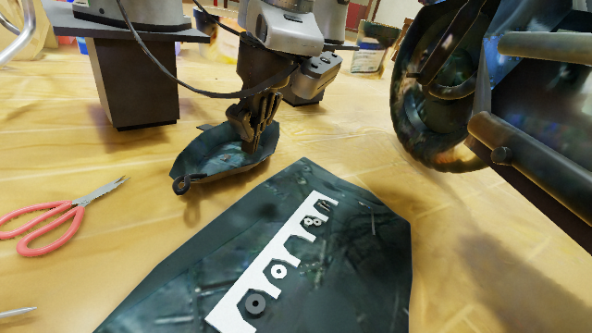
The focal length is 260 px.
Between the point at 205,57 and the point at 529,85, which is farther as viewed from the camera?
the point at 205,57

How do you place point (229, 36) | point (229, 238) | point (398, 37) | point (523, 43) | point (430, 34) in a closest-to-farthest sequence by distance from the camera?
point (523, 43), point (229, 238), point (430, 34), point (229, 36), point (398, 37)

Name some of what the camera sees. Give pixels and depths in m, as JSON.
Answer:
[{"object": "small round washer", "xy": [249, 302], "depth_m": 0.282}, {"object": "bent metal bar", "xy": [14, 49], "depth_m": 0.511}, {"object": "red handled scissors", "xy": [81, 202], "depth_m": 0.364}, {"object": "black mat", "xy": [336, 297], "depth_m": 0.313}, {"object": "white slotted plastic strip", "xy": [275, 250], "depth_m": 0.347}, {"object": "paint pail", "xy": [368, 36], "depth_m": 1.256}]

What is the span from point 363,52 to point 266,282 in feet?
4.21

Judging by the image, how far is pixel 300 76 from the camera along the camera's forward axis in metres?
0.28

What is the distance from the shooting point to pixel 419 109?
0.66 metres

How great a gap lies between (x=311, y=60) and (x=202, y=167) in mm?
292

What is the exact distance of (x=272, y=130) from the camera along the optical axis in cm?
58.3

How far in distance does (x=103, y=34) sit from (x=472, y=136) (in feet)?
1.80

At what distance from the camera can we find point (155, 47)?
490 mm

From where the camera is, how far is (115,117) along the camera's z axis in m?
0.51

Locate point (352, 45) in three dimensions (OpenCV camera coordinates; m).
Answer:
(0.171, -0.363, 0.774)

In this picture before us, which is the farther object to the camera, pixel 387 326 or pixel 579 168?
pixel 387 326

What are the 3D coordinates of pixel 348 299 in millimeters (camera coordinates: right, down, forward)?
(64, 162, 314)

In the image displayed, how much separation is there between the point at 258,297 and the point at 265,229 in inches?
4.14

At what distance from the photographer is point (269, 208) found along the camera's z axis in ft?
1.36

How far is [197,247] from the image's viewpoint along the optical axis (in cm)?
33.3

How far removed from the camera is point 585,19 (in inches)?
12.07
